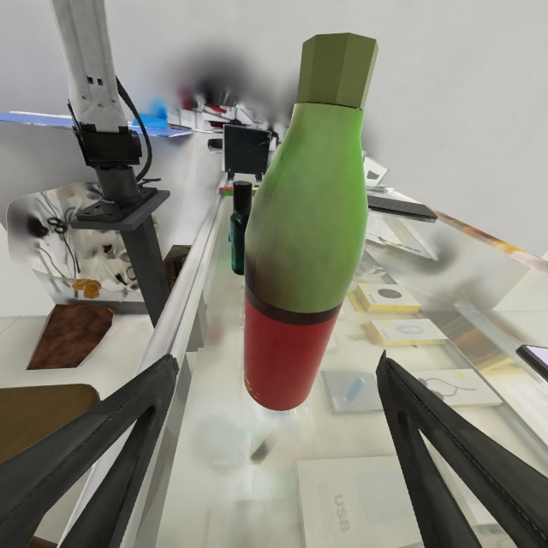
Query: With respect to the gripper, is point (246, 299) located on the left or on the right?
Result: left
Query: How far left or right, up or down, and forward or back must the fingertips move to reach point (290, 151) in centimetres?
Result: 0.4 to the right / 8.5 up / 2.2 forward
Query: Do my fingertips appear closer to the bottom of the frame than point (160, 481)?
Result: no
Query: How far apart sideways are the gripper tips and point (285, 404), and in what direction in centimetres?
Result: 0.6 to the right
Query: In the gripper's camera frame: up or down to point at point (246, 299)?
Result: up
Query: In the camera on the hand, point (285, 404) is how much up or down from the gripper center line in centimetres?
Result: 6.5 down
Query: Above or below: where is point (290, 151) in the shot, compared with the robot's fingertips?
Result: above
